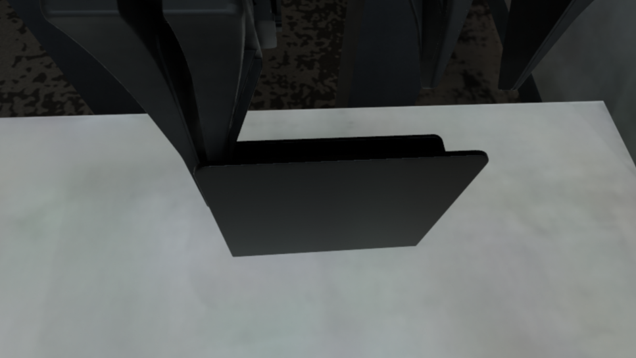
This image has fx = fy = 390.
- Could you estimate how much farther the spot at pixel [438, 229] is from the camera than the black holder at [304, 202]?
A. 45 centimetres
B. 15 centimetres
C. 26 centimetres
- B
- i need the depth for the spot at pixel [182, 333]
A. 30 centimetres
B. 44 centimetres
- A
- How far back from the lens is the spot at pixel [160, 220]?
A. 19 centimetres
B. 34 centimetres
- B
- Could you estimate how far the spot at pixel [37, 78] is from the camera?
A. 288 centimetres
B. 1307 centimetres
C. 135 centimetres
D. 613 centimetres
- C
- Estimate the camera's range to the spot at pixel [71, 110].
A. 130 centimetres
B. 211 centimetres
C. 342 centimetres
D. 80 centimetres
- A
